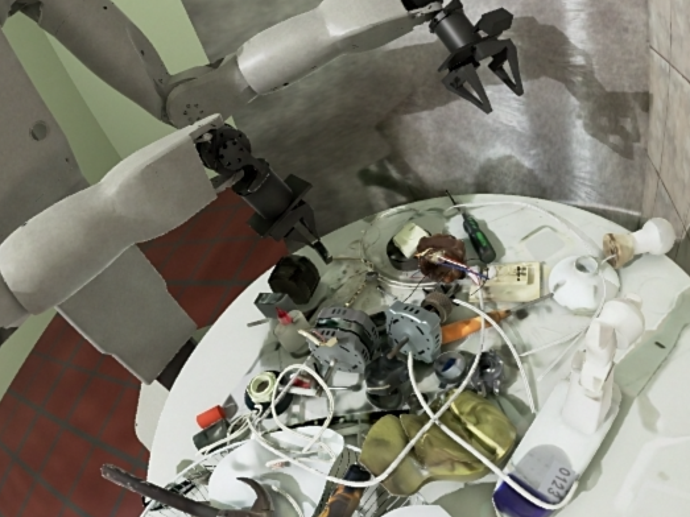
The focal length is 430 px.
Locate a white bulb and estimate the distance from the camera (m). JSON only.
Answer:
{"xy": [662, 235], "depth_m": 0.530}

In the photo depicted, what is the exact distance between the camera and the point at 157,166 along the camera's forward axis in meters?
0.448

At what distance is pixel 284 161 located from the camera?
967 millimetres

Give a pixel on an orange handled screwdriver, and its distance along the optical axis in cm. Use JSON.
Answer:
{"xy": [447, 330], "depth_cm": 59.7}

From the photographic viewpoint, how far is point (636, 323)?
0.319 meters

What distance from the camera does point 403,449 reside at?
43.5 centimetres

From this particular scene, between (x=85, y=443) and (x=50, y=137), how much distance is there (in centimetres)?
173.1

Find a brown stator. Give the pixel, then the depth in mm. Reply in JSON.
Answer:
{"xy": [439, 247], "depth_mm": 652}

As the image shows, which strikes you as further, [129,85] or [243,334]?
[243,334]

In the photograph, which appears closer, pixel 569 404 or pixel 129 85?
pixel 569 404

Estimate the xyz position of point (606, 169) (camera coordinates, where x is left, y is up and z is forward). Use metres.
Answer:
(-0.712, 0.246, 1.002)

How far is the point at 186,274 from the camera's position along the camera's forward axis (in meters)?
2.300

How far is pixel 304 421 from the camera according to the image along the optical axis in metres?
0.585

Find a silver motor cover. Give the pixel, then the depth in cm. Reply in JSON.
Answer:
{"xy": [416, 330], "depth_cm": 56.9}

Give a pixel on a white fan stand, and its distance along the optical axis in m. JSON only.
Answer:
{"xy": [596, 395], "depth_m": 0.359}

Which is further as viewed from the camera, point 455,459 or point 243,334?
point 243,334

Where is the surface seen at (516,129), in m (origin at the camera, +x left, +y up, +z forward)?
(-0.411, 0.311, 0.942)

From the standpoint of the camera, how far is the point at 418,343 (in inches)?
22.71

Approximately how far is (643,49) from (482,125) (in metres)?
0.495

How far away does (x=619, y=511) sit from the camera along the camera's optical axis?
1.156 feet

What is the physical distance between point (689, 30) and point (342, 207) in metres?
0.896

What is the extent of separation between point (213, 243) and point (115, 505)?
154.2cm
